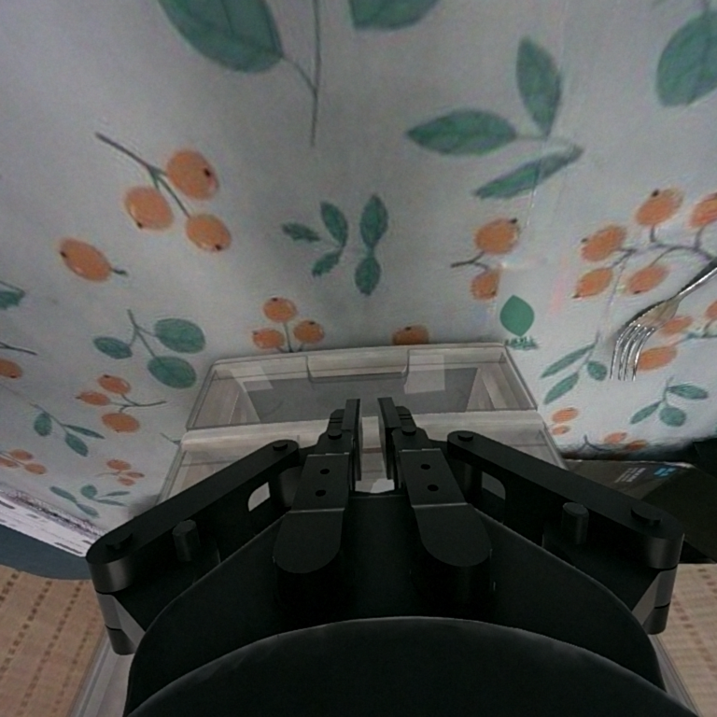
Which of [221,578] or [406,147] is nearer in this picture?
[221,578]

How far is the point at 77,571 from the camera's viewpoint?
22.89 inches

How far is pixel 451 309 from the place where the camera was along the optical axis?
0.212 m

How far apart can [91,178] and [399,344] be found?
0.189 m

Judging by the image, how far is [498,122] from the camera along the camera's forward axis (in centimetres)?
14.3

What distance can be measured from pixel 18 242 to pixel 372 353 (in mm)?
206

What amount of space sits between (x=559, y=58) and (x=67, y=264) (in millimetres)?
256

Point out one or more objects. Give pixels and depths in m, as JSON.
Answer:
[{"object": "silver fork", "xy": [647, 321], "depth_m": 0.220}]

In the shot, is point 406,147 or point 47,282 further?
point 47,282

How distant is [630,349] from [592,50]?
18.4 centimetres

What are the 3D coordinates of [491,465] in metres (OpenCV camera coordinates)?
(0.039, 0.031, 0.095)

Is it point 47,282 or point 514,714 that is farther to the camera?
point 47,282

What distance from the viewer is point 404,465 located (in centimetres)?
8.6

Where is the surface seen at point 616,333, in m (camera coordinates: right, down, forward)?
(0.183, -0.018, 0.231)

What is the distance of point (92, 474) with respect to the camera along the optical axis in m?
0.343

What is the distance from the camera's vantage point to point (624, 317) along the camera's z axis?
0.727 feet

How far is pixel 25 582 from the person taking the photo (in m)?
0.654

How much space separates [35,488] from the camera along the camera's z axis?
358mm
